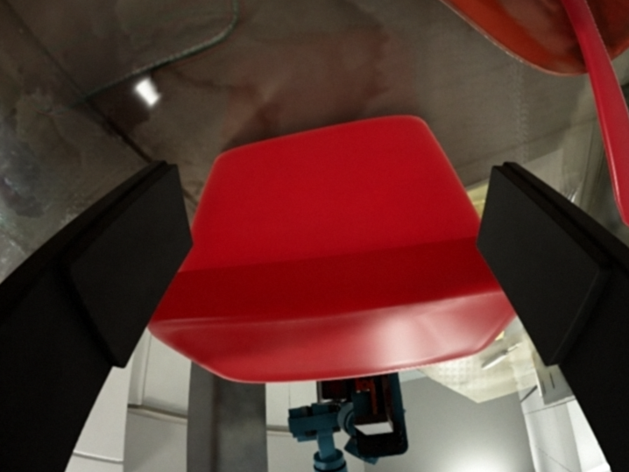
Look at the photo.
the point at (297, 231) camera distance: 0.14 metres
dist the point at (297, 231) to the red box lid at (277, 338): 0.05 metres
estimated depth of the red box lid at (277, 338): 0.14 metres
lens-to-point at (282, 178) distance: 0.17 metres
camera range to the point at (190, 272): 0.13 metres
